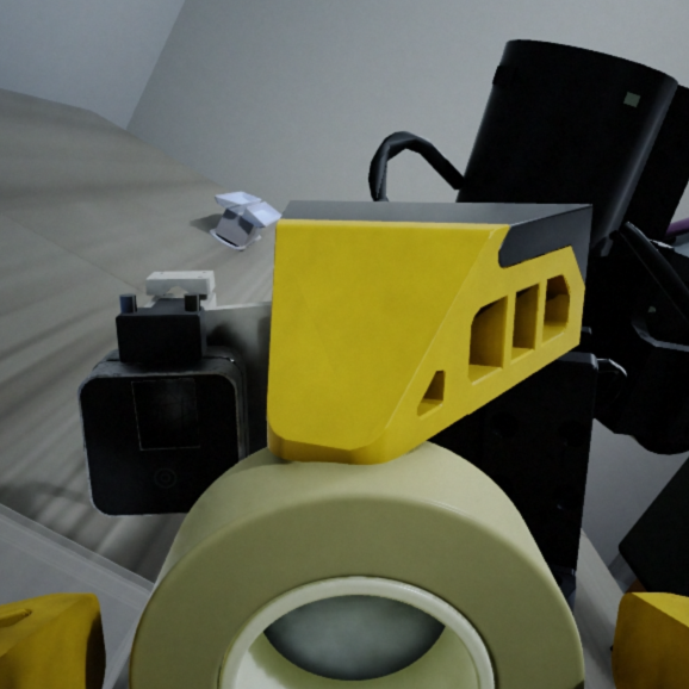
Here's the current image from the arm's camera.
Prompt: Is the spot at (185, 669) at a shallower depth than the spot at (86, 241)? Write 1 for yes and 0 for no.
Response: 1

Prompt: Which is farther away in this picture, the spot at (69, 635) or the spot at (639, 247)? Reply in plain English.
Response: The spot at (639, 247) is further away.

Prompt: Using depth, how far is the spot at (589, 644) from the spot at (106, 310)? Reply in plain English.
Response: Best guess: 510 mm.

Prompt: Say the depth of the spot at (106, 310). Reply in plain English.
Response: 588 mm.

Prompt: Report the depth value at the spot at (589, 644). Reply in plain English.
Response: Somewhere near 514 mm.

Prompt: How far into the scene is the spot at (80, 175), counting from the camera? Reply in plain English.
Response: It's 1007 mm away.

